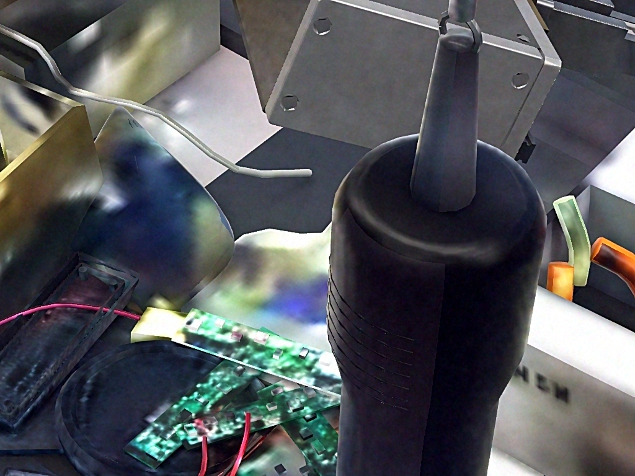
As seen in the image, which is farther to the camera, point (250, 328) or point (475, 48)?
point (250, 328)

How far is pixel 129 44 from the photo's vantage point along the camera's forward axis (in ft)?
3.108

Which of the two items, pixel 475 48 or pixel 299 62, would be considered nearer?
pixel 475 48

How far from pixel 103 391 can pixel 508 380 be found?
1.338 ft

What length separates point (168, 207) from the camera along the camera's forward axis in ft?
2.921

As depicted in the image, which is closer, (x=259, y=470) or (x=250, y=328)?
(x=259, y=470)

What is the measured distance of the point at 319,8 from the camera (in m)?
0.472

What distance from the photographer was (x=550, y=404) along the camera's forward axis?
664 mm

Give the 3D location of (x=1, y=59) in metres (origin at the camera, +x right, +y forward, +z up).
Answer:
(-0.164, 0.894, 0.093)

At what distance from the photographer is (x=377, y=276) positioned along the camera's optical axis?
0.402 m

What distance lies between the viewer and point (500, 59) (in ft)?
1.613

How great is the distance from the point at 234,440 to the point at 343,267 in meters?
0.400

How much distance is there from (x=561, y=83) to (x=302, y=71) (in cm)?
50.0

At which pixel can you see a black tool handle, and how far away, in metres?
(459, 307), 0.403 metres

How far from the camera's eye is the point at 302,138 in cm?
96.9

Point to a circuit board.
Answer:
[229,423]

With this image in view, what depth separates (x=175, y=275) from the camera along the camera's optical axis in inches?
34.33

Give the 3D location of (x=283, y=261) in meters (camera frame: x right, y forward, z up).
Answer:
(-0.017, 0.887, -0.012)

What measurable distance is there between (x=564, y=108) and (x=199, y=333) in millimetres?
266
